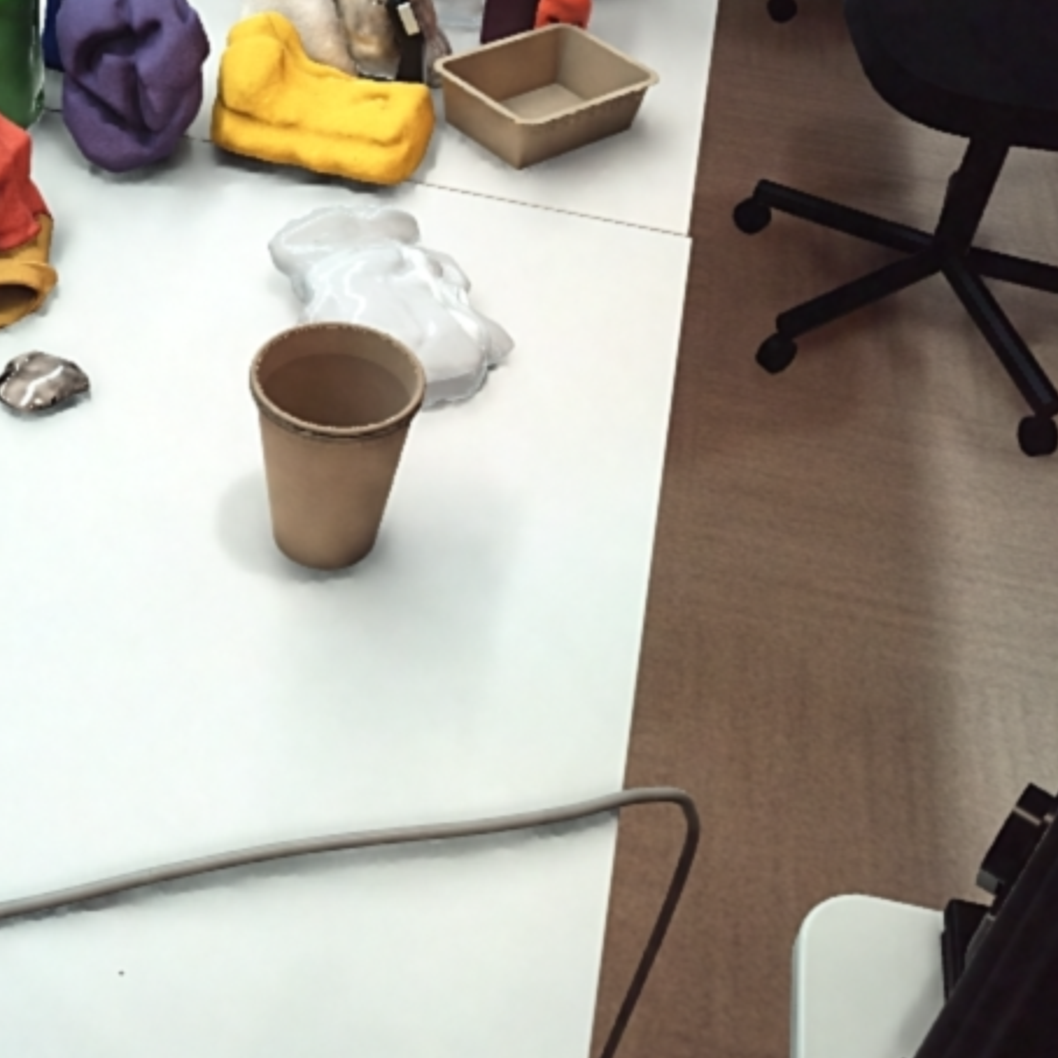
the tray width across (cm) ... 14.9
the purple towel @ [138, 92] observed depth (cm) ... 97.4
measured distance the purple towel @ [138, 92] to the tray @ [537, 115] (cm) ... 30.4
